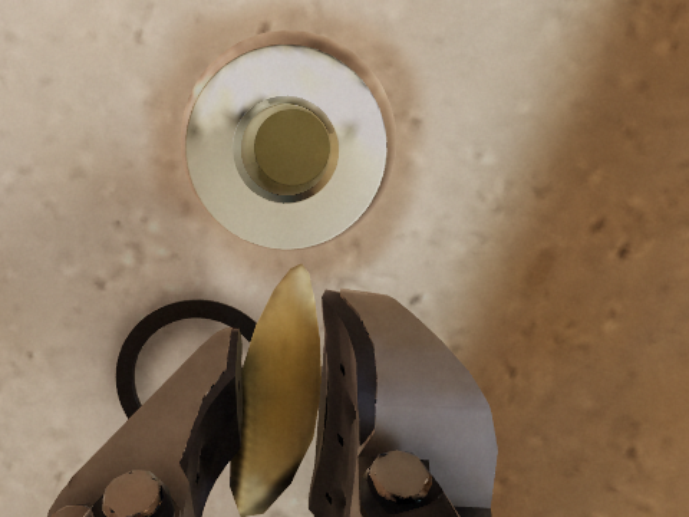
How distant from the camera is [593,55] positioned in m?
0.160

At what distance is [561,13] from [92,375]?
16.6cm

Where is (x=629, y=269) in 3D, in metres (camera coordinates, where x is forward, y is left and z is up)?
(0.169, -0.079, -0.003)

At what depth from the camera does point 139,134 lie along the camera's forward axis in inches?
6.28

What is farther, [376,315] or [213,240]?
[213,240]

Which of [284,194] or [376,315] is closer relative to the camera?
[376,315]

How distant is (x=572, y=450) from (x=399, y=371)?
11.8 centimetres

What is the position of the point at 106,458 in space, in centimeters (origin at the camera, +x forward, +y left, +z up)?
(9.1, 3.8, -3.2)

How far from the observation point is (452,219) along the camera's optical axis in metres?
0.168

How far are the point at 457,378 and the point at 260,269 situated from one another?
0.095 meters

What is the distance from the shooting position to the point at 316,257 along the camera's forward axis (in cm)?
16.9

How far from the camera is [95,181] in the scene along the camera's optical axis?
16.1 cm

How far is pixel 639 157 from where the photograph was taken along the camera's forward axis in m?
0.164

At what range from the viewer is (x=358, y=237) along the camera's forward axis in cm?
16.8

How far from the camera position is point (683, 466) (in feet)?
0.552

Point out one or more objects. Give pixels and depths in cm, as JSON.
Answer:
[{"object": "black washer", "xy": [127, 364], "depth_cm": 16.8}]

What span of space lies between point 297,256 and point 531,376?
3.04 inches
